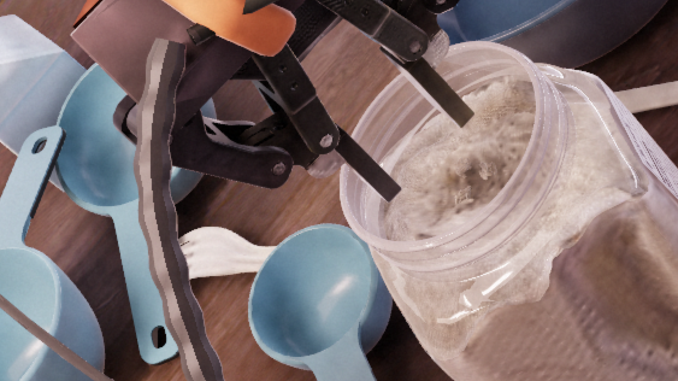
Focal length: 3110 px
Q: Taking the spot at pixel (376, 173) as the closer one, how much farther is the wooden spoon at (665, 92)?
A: around 18.2 centimeters
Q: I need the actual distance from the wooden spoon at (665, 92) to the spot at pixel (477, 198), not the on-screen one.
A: around 16.1 centimeters
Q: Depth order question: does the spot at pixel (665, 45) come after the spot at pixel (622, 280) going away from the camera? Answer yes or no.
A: yes
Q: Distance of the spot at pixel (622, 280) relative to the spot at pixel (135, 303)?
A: around 32.1 centimeters
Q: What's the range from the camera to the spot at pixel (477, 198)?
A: around 113.1 centimeters
